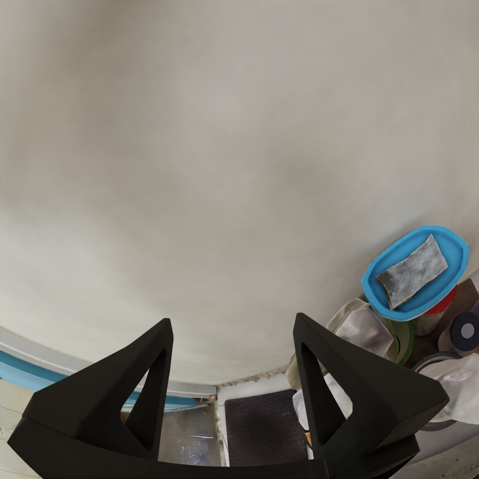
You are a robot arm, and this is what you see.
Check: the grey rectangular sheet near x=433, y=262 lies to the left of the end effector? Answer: No.
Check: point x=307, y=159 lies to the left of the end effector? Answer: No.
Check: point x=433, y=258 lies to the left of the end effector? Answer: No.
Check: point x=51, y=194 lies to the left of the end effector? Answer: Yes.
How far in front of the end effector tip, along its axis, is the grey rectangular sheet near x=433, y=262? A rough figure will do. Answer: 4 inches.
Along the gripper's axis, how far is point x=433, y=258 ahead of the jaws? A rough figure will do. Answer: 5 inches.
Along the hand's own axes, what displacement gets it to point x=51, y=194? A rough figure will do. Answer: Left by 7 inches, then up by 2 inches, then forward by 4 inches.
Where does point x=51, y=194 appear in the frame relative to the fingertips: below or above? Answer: Above.
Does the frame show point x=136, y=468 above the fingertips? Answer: No.
